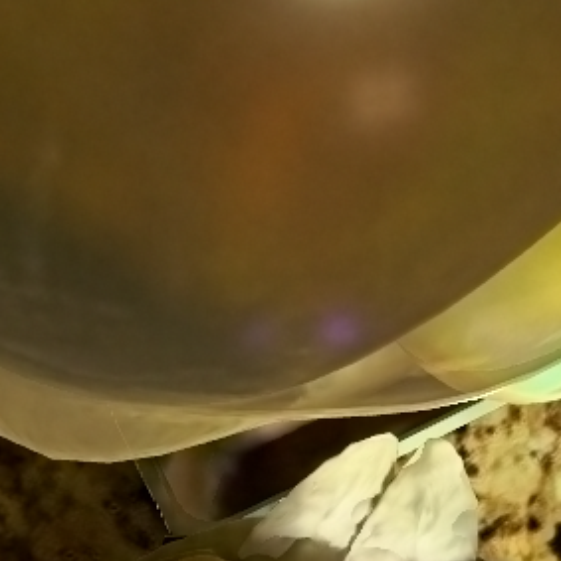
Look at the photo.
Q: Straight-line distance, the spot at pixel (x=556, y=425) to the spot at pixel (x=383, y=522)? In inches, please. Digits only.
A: 5.9
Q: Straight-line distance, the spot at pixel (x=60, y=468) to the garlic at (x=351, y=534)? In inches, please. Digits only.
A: 5.4
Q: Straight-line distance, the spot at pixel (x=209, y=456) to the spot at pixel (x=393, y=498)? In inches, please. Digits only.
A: 4.3
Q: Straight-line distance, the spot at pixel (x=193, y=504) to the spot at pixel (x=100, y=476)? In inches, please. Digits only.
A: 1.7
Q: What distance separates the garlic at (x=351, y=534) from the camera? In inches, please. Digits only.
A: 4.2
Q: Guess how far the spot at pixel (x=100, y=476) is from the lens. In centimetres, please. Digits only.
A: 21.1
